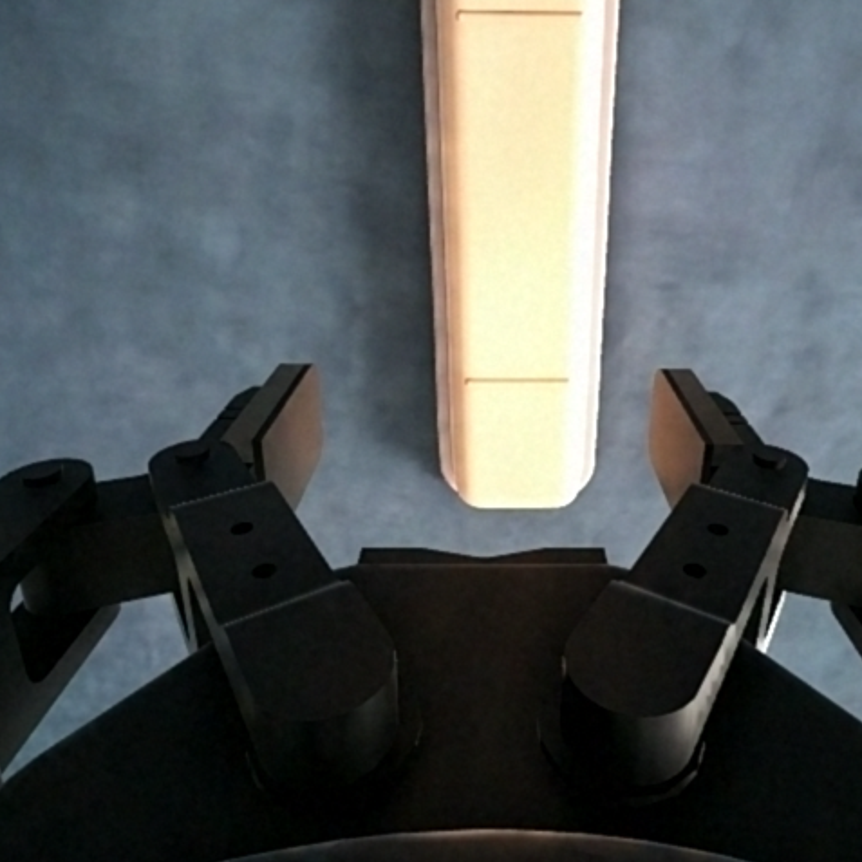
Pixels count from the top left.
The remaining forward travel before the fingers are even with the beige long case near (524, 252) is 5.3 cm.
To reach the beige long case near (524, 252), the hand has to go right.
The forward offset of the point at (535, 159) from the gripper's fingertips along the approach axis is 5.2 cm.
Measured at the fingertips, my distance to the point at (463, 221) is 6.2 cm.
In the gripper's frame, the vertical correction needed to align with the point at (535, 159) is 4.7 cm up.
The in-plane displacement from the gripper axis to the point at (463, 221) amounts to 0.7 cm to the left and 3.0 cm up.
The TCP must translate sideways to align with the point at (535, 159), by 1.3 cm to the right.
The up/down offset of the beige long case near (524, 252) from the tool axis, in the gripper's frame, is 2.2 cm up.
